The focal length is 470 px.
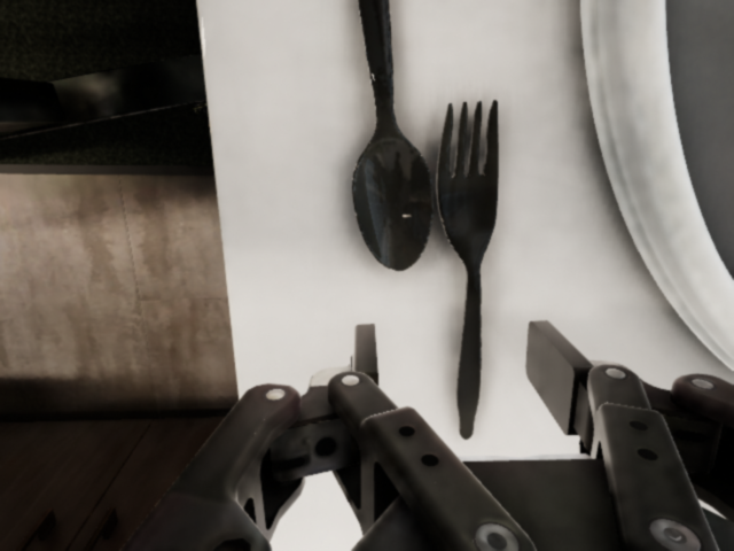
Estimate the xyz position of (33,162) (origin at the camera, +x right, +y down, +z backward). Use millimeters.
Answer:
(-702, -238, -986)

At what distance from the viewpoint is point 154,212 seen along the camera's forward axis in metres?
1.033

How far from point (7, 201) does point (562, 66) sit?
1202 mm

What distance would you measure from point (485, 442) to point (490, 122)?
14.4cm

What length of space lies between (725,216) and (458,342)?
108 millimetres

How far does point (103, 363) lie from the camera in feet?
3.749

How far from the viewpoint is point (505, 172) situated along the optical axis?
0.182m

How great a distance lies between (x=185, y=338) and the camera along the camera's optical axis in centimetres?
112.9

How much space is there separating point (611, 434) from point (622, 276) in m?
0.126

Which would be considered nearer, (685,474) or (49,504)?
(685,474)

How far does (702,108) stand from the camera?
0.156m

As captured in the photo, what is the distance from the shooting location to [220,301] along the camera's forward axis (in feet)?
3.617

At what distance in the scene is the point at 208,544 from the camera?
0.072 metres

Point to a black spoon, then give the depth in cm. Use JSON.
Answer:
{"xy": [403, 186], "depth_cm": 18.1}

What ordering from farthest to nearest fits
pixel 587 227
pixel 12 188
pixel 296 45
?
pixel 12 188, pixel 587 227, pixel 296 45

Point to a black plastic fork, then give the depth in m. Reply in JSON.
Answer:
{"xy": [475, 225], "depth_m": 0.182}

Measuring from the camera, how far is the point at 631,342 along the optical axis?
0.207 m

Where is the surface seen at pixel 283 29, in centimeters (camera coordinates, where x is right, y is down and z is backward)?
(-2.9, -8.6, -16.4)
